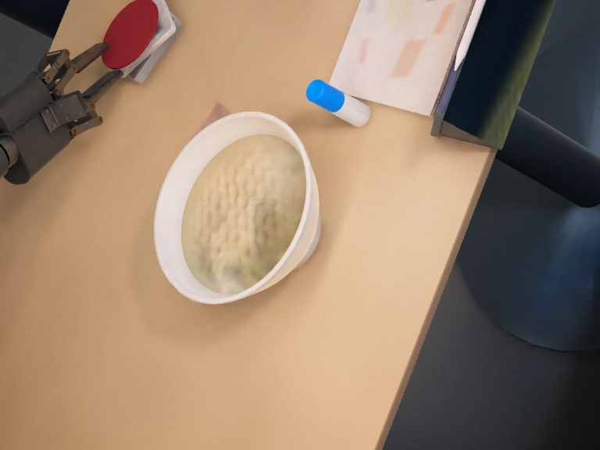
more distant: the white stylus located at (469,35) or the red round coaster located at (126,30) ... the red round coaster
larger camera distance the small gray box located at (143,73) or point (452,124) ... the small gray box located at (143,73)
the white bowl located at (214,201) range from camera ... 2.07 m
